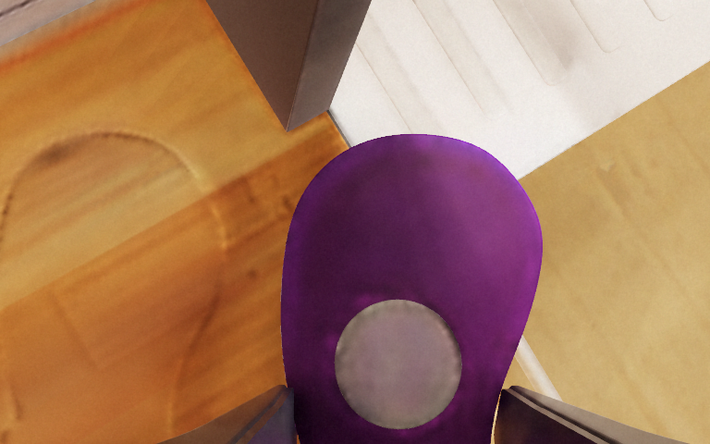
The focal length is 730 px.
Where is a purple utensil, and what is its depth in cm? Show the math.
Pixel: (380, 240)
Endpoints: (281, 289), (535, 289)
Apparent size = 535 - 281 = 254 px
Physical size ≈ 3.9 cm
Depth = focal length * physical size / apparent size = 730 * 3.9 / 254 = 11.2 cm
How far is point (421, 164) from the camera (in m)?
0.115
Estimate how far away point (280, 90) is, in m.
0.150
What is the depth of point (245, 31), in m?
0.150
